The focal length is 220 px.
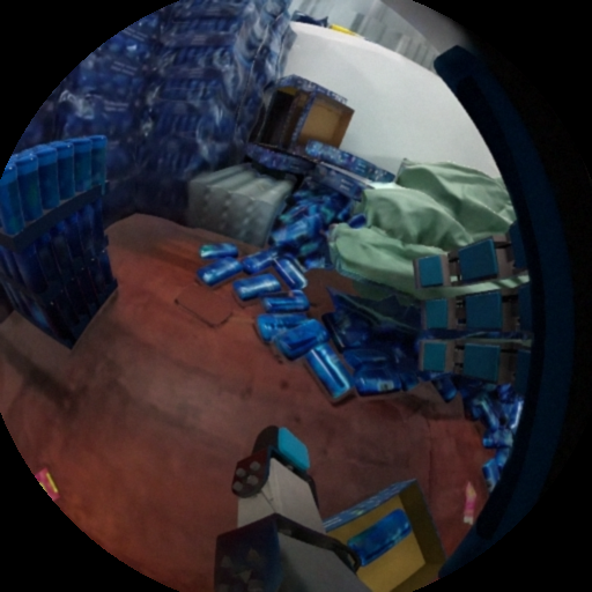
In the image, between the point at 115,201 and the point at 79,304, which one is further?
the point at 115,201

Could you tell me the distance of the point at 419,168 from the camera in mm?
307

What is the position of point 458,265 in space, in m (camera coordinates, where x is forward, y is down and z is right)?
(0.130, -0.023, 0.120)

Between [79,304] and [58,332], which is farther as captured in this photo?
[79,304]

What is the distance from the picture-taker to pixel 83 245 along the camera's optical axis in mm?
146

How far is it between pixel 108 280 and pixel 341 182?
36.1cm

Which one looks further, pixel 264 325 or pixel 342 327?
pixel 342 327

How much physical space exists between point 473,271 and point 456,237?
0.167 metres

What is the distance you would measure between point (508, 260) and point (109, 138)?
523 millimetres

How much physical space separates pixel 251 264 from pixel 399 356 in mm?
248

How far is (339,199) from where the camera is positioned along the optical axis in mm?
358

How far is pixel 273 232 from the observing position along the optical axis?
354 mm

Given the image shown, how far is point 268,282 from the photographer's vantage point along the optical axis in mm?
303

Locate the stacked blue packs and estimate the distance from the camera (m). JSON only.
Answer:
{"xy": [192, 97], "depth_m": 0.239}

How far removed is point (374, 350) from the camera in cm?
26.6

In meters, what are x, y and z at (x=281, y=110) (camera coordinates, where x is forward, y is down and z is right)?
(0.459, -0.521, -0.041)

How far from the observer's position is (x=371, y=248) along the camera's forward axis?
215 mm

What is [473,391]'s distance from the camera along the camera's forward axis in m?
0.253
